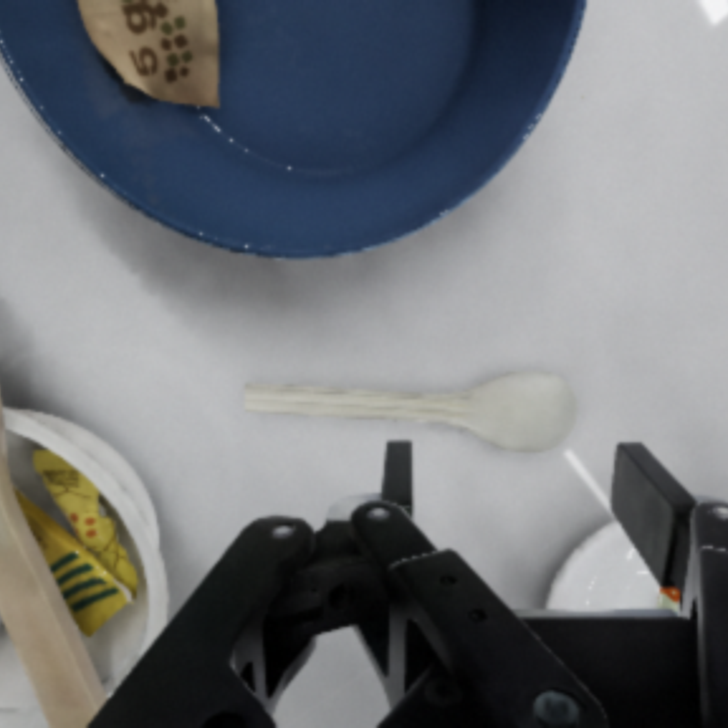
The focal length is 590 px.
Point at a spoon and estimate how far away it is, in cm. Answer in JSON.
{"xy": [496, 418], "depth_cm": 26.5}
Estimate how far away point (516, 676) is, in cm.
7.5
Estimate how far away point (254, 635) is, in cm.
9.4
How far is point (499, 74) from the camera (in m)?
0.21
